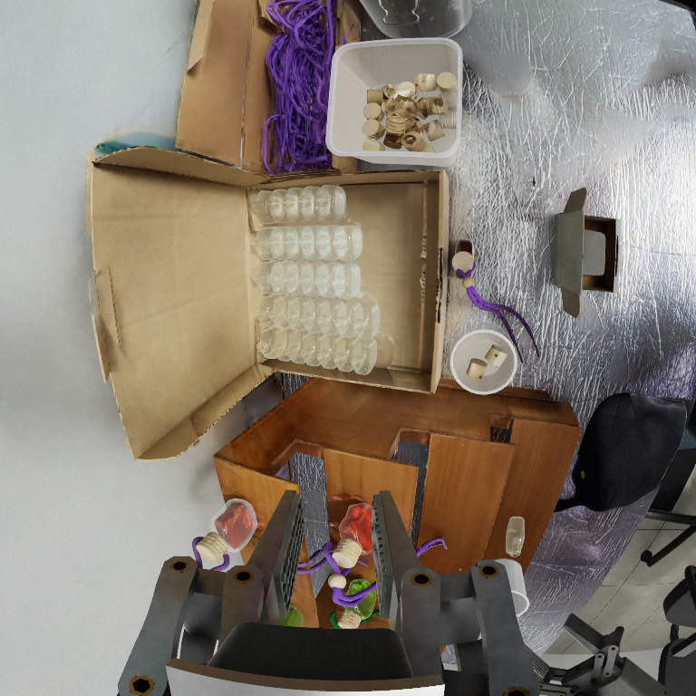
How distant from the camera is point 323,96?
318 mm

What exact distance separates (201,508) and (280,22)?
22.03 inches

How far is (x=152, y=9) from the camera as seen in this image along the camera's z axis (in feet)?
0.536

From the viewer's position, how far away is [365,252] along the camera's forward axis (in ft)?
1.208

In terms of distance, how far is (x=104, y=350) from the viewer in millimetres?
178

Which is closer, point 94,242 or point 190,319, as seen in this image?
point 94,242

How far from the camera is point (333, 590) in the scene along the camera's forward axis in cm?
20.5

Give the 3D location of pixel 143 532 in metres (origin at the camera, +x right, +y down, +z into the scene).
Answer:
(-0.189, 0.171, 0.257)

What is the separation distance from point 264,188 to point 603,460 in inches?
19.71

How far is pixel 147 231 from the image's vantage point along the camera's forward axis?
21.0 centimetres

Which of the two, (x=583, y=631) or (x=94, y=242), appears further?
(x=583, y=631)

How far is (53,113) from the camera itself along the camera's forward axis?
0.441ft

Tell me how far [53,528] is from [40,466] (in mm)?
52

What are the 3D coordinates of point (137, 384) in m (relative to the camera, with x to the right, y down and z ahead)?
(-0.147, 0.026, 0.215)

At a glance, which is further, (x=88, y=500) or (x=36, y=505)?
(x=88, y=500)

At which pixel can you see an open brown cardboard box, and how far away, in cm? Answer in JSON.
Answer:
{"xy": [205, 67], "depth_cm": 22.7}

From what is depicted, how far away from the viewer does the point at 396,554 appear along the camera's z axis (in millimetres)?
100

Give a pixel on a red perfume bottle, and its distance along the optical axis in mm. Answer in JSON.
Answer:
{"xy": [239, 516], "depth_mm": 233}

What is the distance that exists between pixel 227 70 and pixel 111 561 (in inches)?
18.56
